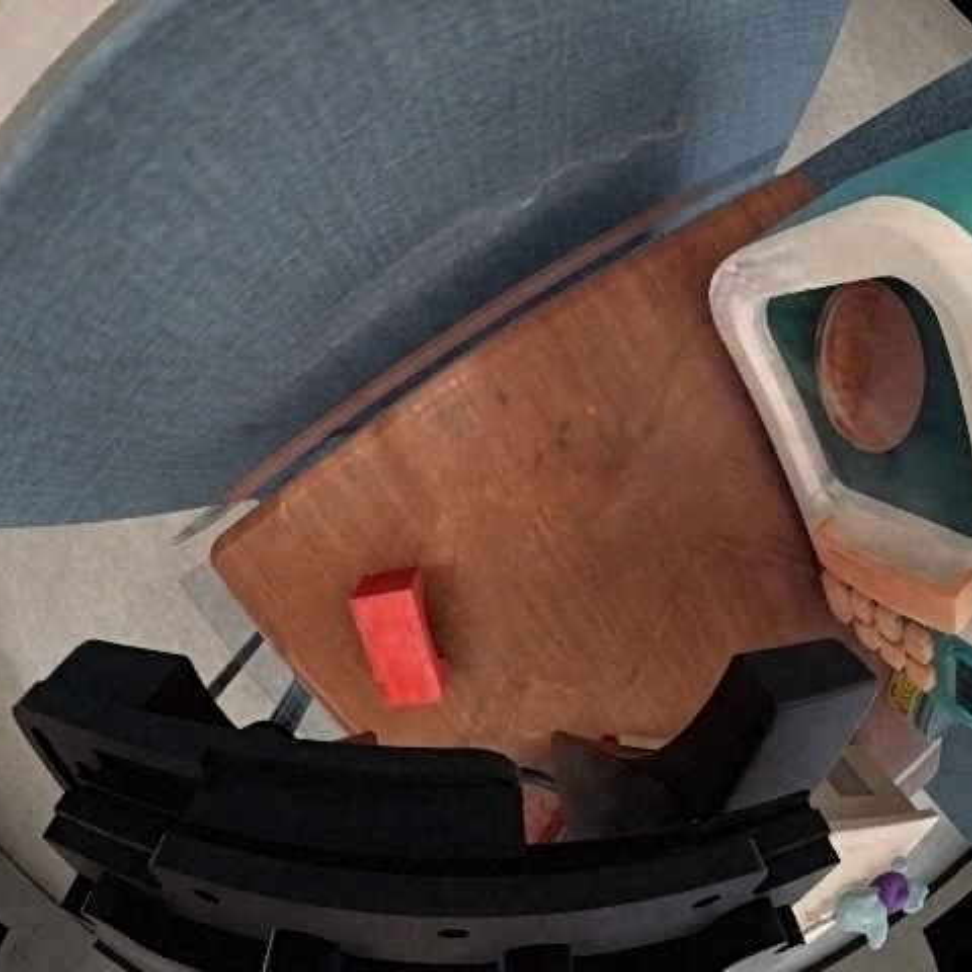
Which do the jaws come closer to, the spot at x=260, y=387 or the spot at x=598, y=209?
spot at x=260, y=387
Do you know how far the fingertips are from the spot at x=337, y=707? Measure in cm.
13.0
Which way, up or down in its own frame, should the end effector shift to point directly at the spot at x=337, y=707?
down
